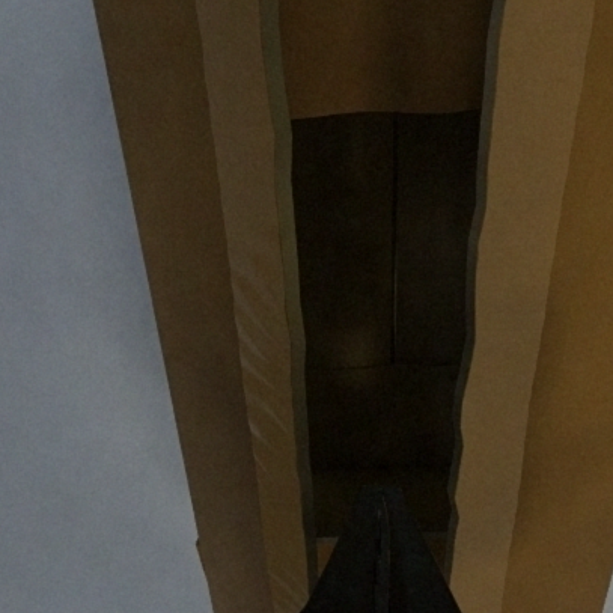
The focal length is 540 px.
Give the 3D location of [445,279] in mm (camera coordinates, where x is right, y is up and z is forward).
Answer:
(65, 12, 240)

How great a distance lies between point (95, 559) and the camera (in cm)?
34.7

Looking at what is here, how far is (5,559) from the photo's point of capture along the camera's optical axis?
355 mm

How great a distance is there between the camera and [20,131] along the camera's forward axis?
0.241 meters

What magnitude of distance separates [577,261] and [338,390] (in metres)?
0.177

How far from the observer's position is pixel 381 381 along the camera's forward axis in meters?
0.263

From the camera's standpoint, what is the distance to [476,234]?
9.1 cm

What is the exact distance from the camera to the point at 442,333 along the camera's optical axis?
0.252m

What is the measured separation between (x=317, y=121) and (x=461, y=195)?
0.068m

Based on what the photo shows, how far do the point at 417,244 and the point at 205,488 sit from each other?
0.455ft

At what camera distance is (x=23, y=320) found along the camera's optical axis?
28.0cm

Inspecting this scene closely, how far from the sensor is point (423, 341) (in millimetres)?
254

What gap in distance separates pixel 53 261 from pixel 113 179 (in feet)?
0.172

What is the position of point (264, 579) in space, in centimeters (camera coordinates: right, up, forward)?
(-1.0, -6.8, 13.3)

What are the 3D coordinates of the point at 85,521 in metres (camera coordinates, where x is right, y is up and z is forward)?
(-0.131, -0.131, 0.334)

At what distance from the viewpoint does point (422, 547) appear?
7.0cm

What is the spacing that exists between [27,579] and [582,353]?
1.254 feet
